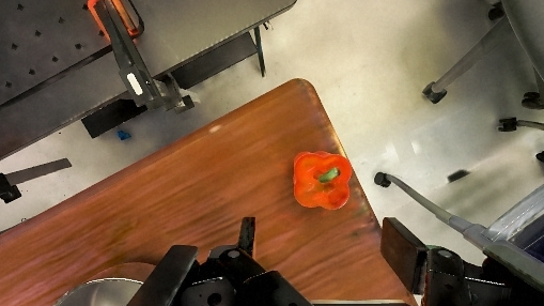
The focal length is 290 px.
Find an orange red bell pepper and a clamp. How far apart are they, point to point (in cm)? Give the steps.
Orange red bell pepper: at (312, 176), depth ~ 21.9 cm
Clamp: at (103, 6), depth ~ 25.2 cm
Difference across the image ~ 22.9 cm
Depth difference = 25.2 - 21.9 = 3.3 cm
Straight-line distance = sqrt(difference across the image**2 + depth difference**2) = sqrt(22.9**2 + 3.3**2) = 23.1 cm
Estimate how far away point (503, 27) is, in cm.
88.0
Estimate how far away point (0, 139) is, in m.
0.29
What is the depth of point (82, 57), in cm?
27.6
